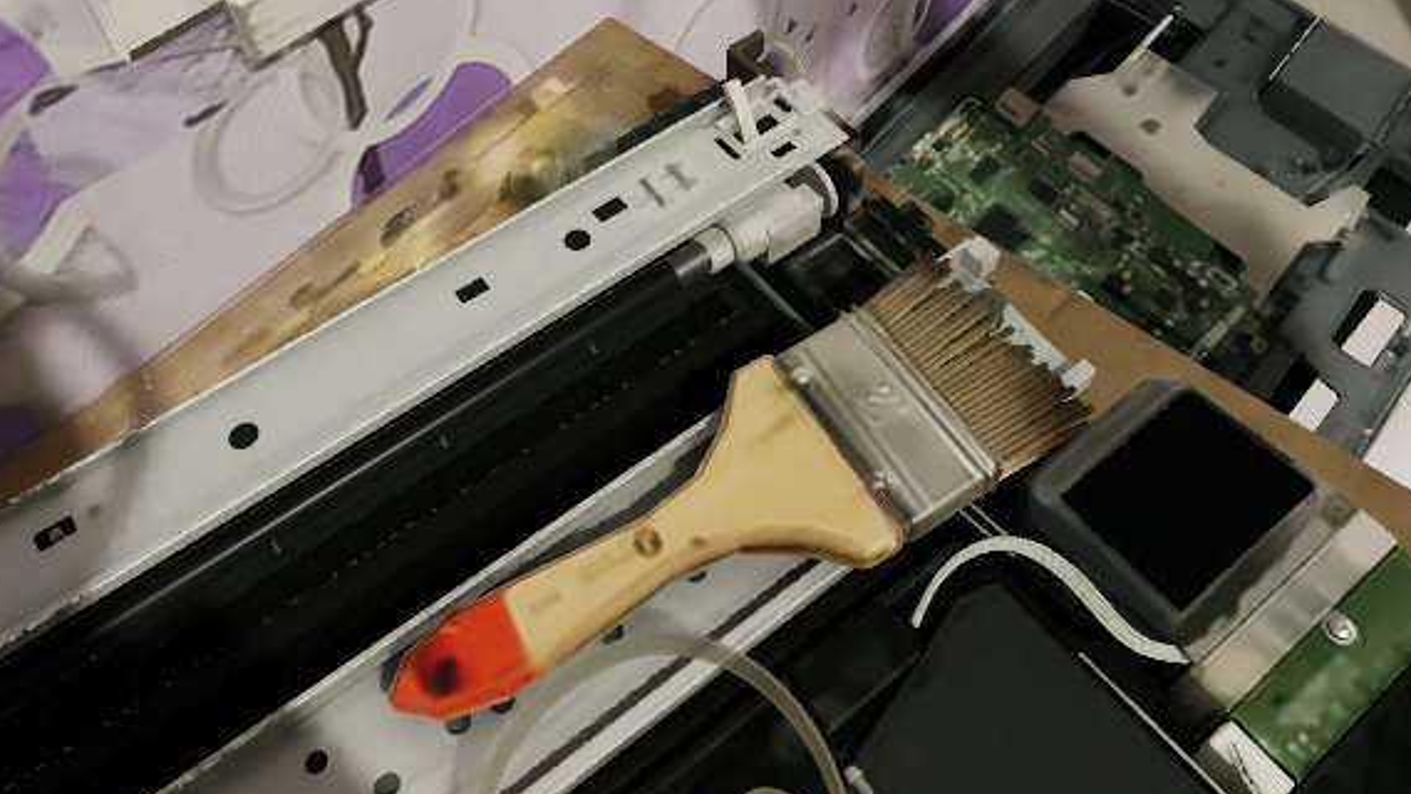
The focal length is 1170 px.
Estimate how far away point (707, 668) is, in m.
0.28
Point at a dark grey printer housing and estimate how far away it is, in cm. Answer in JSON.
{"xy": [1161, 8], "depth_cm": 85.8}
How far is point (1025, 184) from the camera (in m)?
0.77
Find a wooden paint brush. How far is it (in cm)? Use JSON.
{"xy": [889, 428], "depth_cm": 30.5}
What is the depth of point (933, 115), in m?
0.81
